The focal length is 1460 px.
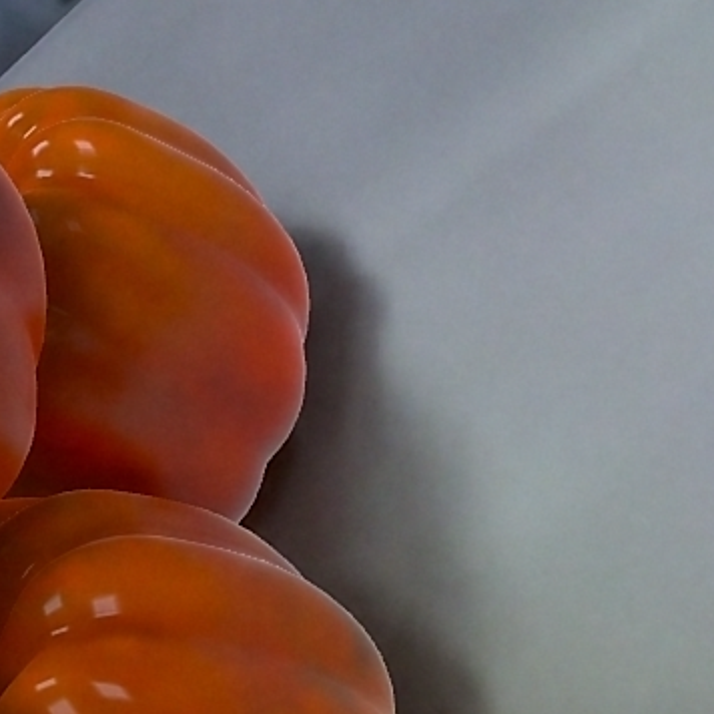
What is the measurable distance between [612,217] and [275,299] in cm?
5.2

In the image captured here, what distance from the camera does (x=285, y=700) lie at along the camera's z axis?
15.6 centimetres

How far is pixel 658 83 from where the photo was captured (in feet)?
0.766

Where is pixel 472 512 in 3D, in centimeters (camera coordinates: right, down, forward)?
(1.7, 2.2, 21.0)

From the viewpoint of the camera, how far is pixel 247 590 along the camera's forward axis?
16.5 cm

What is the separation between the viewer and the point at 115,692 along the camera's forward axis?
0.146 meters

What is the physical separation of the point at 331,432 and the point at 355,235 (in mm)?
41

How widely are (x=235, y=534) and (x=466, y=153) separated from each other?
0.316 ft

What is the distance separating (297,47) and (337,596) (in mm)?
131

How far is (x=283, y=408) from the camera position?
8.79 inches

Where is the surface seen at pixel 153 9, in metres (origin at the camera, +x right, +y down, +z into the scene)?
(-0.048, -0.081, 0.350)

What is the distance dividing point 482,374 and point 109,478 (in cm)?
5.9

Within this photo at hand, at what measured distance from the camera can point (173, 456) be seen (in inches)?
8.13

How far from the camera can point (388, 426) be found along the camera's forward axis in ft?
0.753

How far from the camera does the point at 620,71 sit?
24.0 centimetres

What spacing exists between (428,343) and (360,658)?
72 mm

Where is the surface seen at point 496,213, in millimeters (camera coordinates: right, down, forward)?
(23, -23, 240)

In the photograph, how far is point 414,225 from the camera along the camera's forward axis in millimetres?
251
